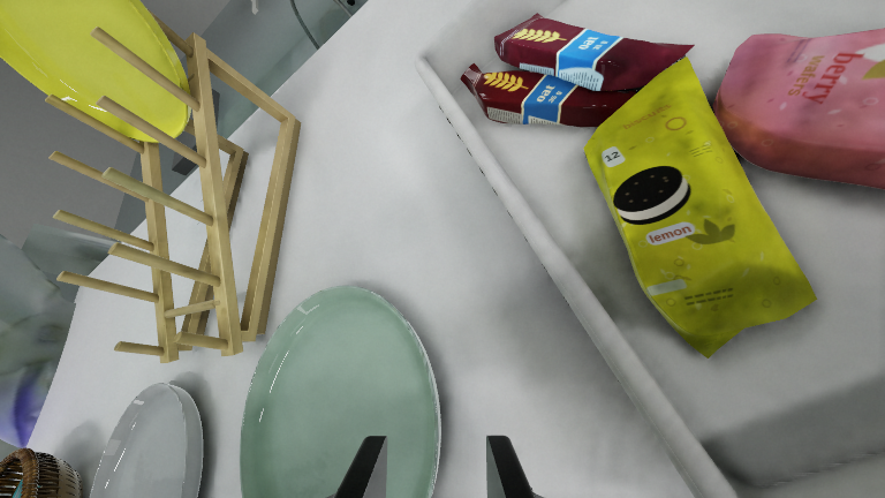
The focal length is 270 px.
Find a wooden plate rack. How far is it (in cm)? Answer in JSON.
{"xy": [220, 216], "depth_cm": 25.3}
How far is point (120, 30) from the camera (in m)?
0.239
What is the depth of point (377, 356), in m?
0.197
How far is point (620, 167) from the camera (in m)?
0.136
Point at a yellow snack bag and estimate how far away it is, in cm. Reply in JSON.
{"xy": [647, 149], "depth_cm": 13.3}
